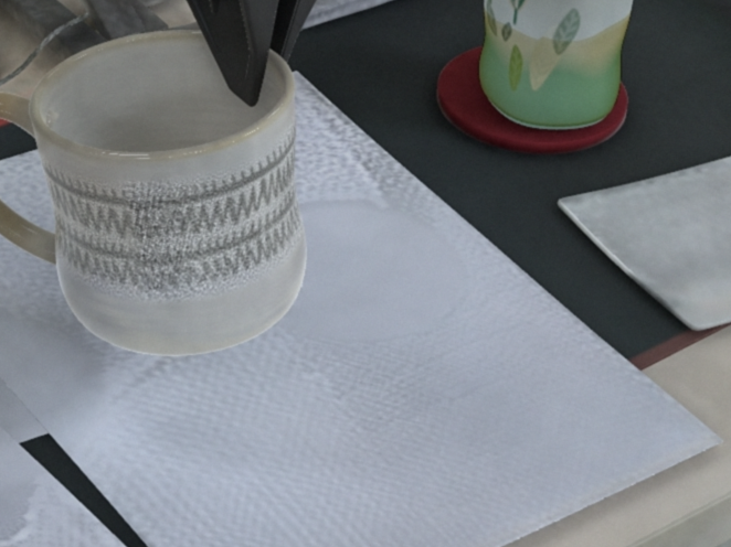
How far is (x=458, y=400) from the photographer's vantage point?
0.859 metres

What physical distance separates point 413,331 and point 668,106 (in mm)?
214

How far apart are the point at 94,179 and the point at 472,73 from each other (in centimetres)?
32.0

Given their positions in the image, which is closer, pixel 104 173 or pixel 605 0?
pixel 104 173

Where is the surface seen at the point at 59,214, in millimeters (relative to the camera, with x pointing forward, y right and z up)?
(788, -105, 20)

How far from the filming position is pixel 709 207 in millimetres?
969

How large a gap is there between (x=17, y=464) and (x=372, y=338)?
15.1 cm

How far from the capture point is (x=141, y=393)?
0.852 m

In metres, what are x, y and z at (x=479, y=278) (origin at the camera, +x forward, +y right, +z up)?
(0.921, 0.046, -0.002)

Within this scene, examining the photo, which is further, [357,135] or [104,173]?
[357,135]

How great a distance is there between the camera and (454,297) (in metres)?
0.910

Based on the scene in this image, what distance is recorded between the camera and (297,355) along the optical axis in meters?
0.875

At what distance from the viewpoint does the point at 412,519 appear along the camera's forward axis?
31.62 inches

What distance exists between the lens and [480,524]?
803 millimetres

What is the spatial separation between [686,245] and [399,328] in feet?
0.443

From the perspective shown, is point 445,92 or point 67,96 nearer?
point 67,96

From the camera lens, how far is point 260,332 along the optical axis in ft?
2.629

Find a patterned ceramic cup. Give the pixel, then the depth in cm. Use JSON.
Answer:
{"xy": [158, 156], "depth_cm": 74.6}

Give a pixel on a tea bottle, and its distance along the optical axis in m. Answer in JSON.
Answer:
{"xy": [573, 12], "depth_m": 0.963}
